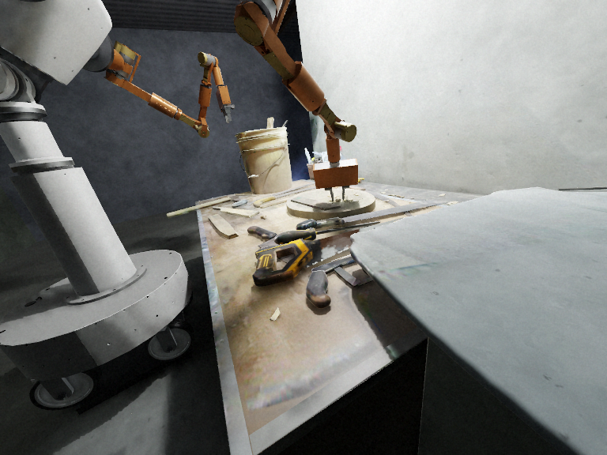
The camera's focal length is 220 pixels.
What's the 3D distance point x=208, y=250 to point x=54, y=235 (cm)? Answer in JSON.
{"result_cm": 47.6}

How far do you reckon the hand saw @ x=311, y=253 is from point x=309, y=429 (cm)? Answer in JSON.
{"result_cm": 34.2}

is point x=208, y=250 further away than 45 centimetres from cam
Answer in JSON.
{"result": true}

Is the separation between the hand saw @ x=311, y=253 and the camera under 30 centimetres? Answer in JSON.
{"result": false}

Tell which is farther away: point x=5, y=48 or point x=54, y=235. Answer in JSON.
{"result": "point x=54, y=235"}

